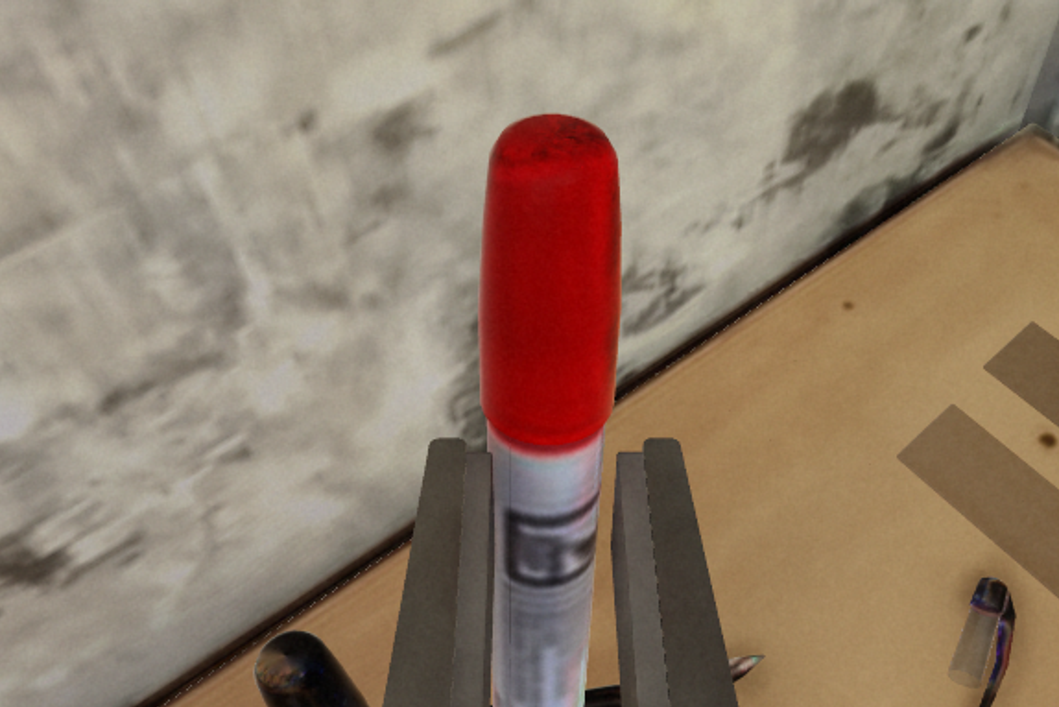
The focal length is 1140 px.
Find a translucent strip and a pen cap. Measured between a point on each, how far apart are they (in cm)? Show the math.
Translucent strip: at (991, 488), depth ~ 35.1 cm
Pen cap: at (962, 667), depth ~ 31.3 cm
Offset in the image plane ~ 5.1 cm
Depth offset = 35.1 - 31.3 = 3.8 cm
Total distance = sqrt(offset in the image plane**2 + depth offset**2) = sqrt(5.1**2 + 3.8**2) = 6.4 cm
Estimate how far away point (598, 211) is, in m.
0.11
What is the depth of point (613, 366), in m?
0.13
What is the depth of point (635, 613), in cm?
11.6
